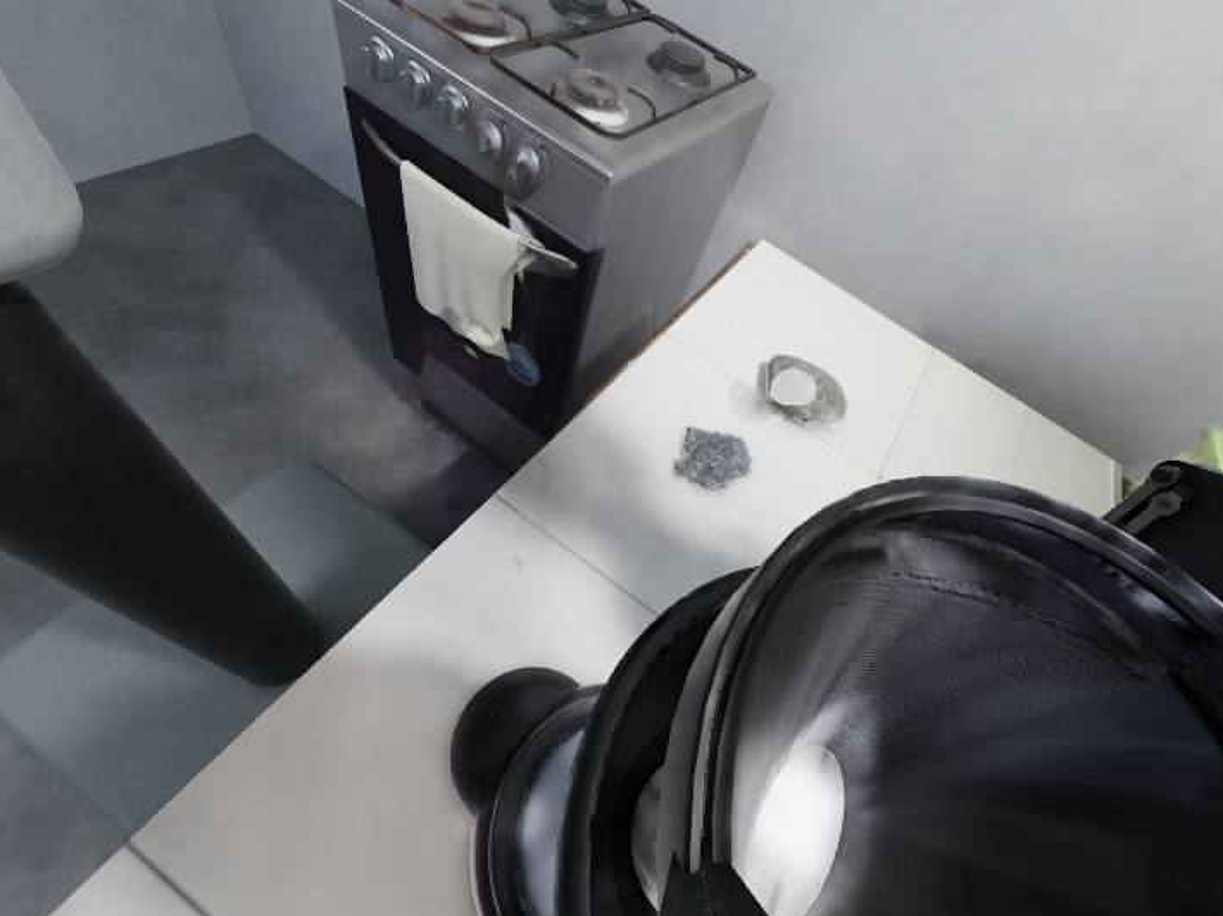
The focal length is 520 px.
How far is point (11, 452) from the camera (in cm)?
31.2
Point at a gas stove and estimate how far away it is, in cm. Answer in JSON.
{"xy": [651, 156], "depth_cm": 70.9}
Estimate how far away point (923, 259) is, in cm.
101.0
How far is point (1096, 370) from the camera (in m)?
0.976
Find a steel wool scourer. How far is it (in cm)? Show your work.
Pixel: (716, 458)
Edges: (682, 445), (748, 472)
Size in the image = √((748 − 682)² + (472 − 445)²) = 71 px
Real size ≈ 7.3 cm
Distance = focal length × real size / size in the image = 520 × 7.3 / 71 = 53.5 cm
